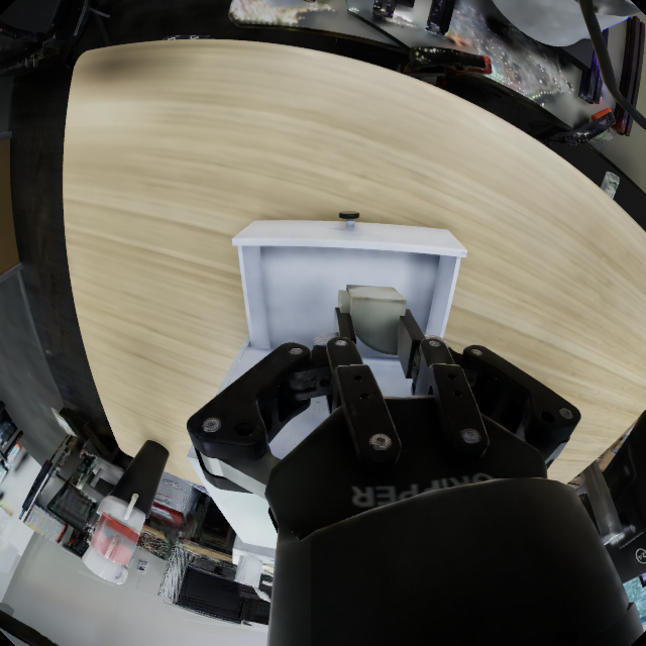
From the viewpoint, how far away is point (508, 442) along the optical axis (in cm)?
7.6

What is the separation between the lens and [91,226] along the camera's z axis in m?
0.252

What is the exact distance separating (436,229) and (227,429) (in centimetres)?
20.6

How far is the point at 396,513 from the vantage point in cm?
3.8

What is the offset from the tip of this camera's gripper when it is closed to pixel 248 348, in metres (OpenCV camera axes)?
(-0.086, 0.020, 0.067)

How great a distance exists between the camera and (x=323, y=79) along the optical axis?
0.568 feet

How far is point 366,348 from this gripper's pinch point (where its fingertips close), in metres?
0.118

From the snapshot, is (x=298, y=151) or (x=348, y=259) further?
(x=348, y=259)

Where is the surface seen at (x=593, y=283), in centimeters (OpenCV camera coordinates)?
(27.2, -4.0, 22.4)

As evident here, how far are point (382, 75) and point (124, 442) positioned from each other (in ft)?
2.221

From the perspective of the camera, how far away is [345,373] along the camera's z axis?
9.8 centimetres

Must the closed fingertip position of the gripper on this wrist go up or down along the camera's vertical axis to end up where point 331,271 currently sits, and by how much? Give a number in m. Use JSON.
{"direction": "up", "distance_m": 0.043}

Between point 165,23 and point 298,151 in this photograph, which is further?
point 165,23

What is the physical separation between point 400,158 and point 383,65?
1001 mm

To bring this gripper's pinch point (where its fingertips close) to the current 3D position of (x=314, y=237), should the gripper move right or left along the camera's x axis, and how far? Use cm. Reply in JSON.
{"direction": "left", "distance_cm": 3.3}

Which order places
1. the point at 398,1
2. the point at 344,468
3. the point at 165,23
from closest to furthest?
the point at 344,468
the point at 398,1
the point at 165,23

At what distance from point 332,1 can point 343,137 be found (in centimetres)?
24.1

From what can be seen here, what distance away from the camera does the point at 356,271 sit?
245 millimetres

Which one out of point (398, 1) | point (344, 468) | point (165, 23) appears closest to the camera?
point (344, 468)

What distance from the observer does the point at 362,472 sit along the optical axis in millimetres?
70

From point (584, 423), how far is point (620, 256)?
0.273 m

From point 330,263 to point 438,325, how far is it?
9.9 centimetres

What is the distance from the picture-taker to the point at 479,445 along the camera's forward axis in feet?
0.225

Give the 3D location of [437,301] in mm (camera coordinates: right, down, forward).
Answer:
(92, -17, 234)

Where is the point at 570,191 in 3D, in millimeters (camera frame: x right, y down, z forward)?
(212, -113, 186)

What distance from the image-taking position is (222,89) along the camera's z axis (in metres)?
0.180

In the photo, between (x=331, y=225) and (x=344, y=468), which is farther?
(x=331, y=225)
